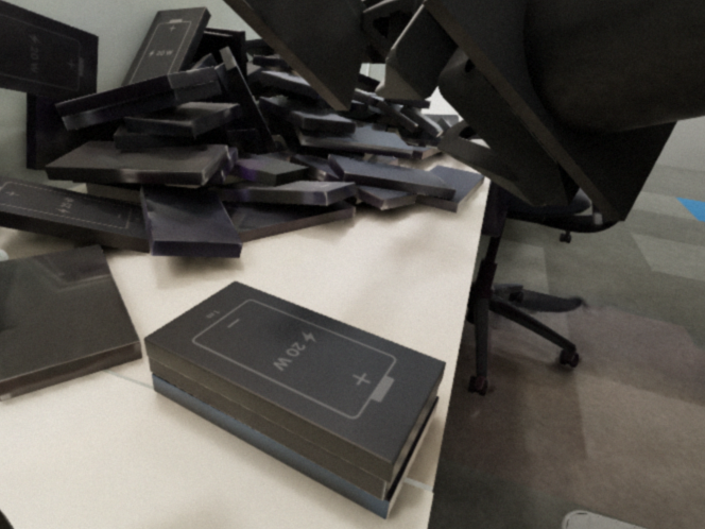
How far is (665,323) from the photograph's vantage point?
5.975 feet

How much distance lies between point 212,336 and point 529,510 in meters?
1.04

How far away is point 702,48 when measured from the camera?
0.320 ft

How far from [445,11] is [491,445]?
126.4 centimetres

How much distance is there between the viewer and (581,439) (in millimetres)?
1258

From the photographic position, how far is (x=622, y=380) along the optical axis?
4.888 ft

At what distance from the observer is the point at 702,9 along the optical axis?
9.3 cm

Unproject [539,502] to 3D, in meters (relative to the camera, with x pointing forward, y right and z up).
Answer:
(1.077, 0.439, -0.559)

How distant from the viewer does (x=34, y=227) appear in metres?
0.45

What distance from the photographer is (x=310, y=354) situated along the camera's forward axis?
0.31 m

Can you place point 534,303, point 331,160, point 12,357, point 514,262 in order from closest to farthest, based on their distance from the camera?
point 12,357 < point 331,160 < point 534,303 < point 514,262

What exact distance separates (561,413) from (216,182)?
122.8 cm

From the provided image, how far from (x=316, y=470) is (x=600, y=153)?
229 mm

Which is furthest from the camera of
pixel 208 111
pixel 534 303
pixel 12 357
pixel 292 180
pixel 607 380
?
pixel 534 303

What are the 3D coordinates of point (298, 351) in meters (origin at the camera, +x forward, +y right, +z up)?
(0.309, -0.037, -0.059)

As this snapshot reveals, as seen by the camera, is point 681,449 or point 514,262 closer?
point 681,449

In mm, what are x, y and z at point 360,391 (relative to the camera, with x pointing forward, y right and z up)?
(281, 5, -79)

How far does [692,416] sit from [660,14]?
1671mm

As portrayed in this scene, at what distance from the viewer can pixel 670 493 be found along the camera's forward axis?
1137mm

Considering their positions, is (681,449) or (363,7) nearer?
(363,7)

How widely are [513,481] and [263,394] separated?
3.477 ft

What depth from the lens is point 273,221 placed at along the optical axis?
22.68 inches

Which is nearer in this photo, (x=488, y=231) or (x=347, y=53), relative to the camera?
(x=347, y=53)
